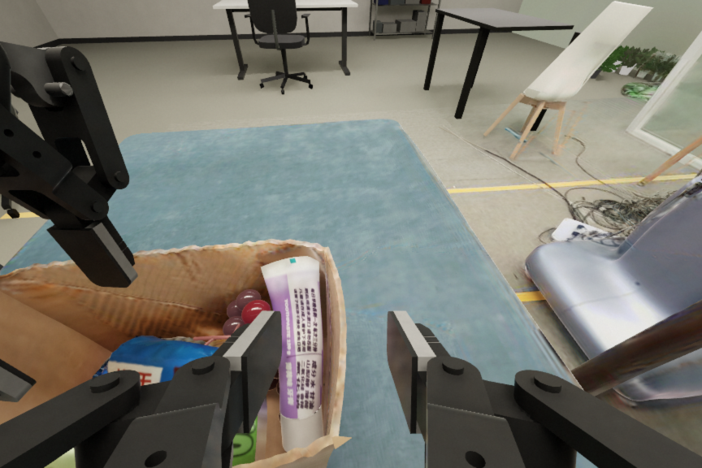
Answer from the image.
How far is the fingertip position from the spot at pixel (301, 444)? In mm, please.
~156 mm
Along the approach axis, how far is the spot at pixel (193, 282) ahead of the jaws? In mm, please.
~122 mm
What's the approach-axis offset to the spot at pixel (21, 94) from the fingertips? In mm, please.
~10 mm
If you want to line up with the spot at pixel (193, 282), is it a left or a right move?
left
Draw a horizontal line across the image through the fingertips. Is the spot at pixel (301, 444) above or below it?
below
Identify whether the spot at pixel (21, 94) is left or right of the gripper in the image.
left
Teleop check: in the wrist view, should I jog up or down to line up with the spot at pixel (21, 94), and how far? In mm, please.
up by 96 mm
